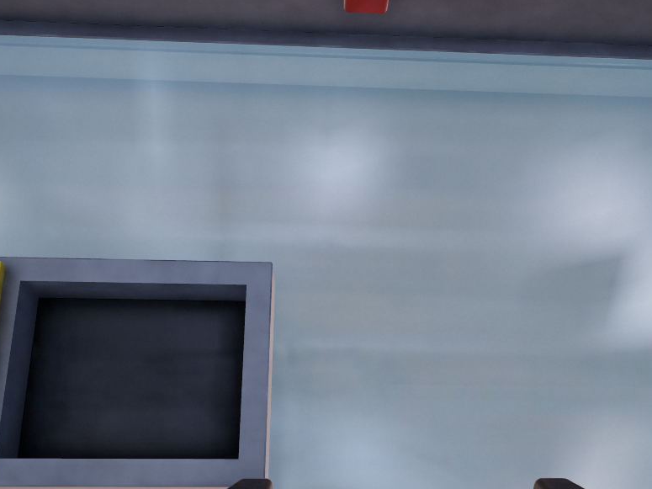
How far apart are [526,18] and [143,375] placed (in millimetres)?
120

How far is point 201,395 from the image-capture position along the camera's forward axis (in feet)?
0.543

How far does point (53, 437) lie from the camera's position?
0.531 feet

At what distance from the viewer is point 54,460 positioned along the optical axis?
149 mm

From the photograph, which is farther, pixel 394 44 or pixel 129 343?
pixel 394 44

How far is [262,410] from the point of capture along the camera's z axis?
153 mm

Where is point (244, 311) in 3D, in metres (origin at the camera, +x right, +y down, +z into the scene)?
(-0.017, 0.014, 0.172)

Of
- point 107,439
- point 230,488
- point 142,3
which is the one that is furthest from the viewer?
point 142,3

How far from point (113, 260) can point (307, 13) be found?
75mm

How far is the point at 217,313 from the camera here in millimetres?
172

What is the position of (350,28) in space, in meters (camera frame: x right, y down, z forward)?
(0.006, -0.052, 0.196)

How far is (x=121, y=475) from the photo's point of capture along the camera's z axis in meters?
0.148

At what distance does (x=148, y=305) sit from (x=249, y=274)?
0.082 feet

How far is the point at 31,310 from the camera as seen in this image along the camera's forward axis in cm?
16.7

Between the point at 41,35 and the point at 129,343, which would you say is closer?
the point at 129,343

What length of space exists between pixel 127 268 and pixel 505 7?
104 millimetres

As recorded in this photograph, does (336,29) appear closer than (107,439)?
No

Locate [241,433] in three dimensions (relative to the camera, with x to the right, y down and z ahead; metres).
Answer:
(-0.016, 0.036, 0.151)

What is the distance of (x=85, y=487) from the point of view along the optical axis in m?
0.150

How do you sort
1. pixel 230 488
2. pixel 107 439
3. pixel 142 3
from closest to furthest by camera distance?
pixel 230 488
pixel 107 439
pixel 142 3

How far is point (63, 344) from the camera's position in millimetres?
168

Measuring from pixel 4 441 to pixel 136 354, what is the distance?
2.9 cm
